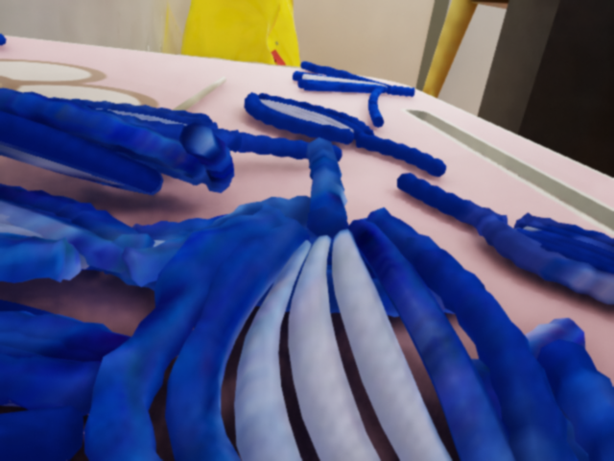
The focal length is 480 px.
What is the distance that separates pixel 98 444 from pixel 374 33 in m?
2.044

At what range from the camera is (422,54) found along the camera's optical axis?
6.224 ft

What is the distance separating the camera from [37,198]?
7.8 cm

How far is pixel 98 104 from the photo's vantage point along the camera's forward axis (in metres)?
0.130

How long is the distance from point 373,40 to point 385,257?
201.2 centimetres

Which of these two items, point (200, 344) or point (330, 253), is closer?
point (200, 344)

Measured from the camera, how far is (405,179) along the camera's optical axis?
14.0cm

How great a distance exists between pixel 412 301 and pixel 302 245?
20 millimetres

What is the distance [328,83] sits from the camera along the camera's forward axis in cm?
30.2

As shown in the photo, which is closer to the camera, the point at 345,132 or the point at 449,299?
the point at 449,299

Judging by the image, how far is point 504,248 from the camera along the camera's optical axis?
0.104 metres

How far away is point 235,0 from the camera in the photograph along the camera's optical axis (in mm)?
932

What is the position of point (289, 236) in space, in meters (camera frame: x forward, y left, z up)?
(0.072, 0.003, -0.001)

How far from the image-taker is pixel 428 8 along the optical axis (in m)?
1.830

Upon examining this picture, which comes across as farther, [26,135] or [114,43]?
[114,43]

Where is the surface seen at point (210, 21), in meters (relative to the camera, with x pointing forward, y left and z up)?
(0.942, 0.191, 0.414)

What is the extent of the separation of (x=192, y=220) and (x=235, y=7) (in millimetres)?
960
